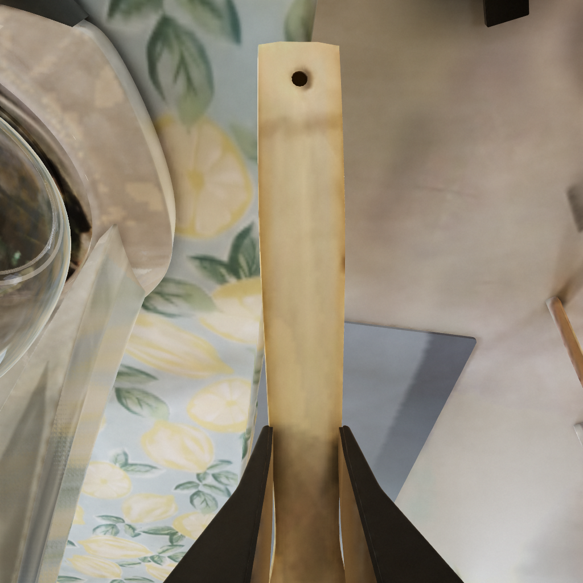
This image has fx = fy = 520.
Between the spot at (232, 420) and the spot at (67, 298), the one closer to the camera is the spot at (67, 298).
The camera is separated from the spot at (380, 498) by five inches.
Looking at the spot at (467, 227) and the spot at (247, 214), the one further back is the spot at (467, 227).
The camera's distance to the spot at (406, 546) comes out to four inches.
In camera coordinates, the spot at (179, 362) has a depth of sixteen inches.
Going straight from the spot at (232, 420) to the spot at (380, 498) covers fourteen inches.
